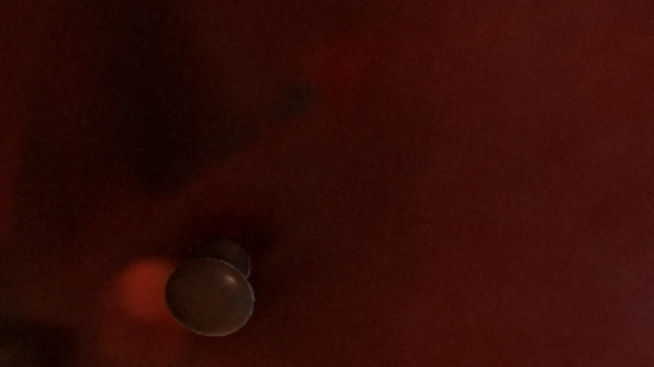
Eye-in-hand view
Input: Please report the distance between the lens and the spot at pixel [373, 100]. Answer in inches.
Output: Close to 8.4 inches.
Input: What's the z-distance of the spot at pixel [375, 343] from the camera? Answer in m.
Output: 0.253 meters.
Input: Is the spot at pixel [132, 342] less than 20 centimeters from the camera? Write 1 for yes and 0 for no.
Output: 0
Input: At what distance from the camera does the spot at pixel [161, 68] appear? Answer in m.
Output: Close to 0.210 meters.
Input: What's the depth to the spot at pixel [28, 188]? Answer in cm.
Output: 22.9 centimeters.
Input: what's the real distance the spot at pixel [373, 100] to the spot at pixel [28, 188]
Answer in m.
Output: roughly 0.113 meters
